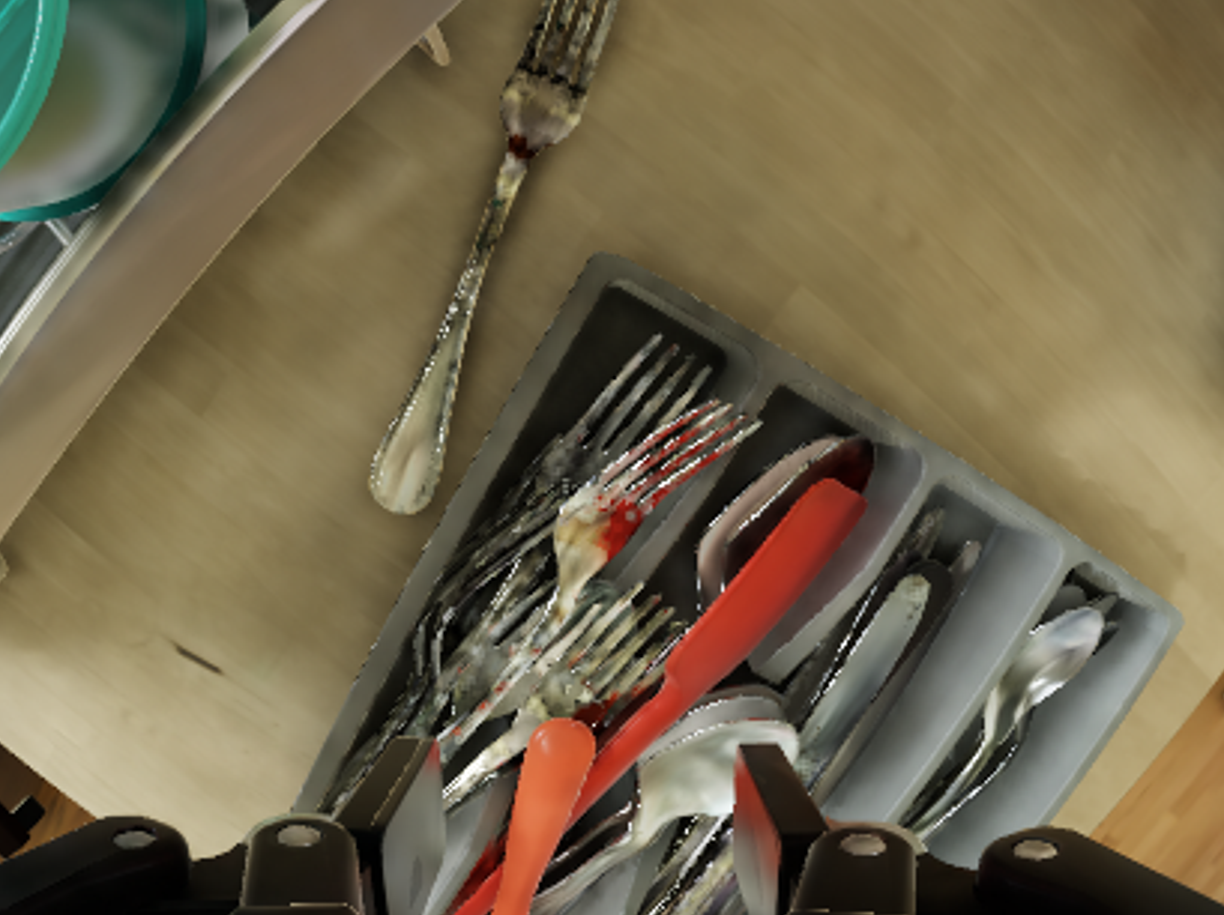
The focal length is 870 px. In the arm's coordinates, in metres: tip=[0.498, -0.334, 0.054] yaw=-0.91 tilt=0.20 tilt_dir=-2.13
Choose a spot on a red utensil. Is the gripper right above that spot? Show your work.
Red utensil: at (773, 578)
Spot straight below the gripper: (568, 549)
Offset right in the image ≈ 0.062 m
Offset up in the image ≈ -0.010 m
Image right, in the arm's axes = (cos(yaw), sin(yaw)) = (cos(-0.91), sin(-0.91)) = (0.614, -0.790)
Image up, in the arm's axes = (-sin(yaw), cos(yaw)) = (0.790, 0.614)
Move = offset right × image right + offset up × image up = 0.062 × (0.614, -0.790) + (-0.010) × (0.790, 0.614) = (0.030, -0.055) m
Target = tip + move = (0.498, -0.334) + (0.030, -0.055) = (0.528, -0.389) m
Length of the move = √(0.030² + (-0.055)²) = 0.063 m
Lined up (within 0.02 m)? 0.063 ≥ 0.02, so no
